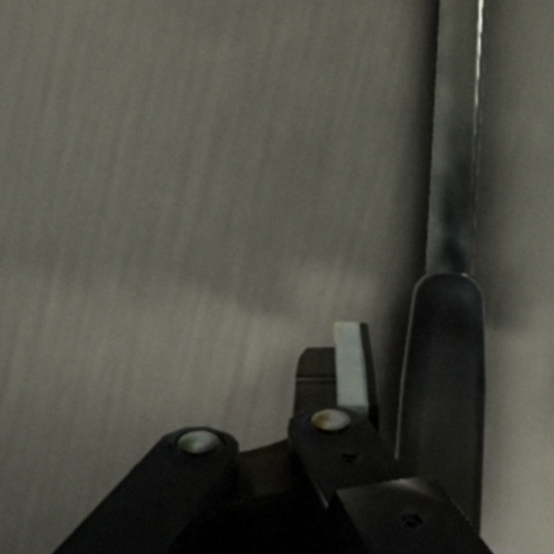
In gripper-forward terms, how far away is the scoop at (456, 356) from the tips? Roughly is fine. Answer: 1 centimetre.
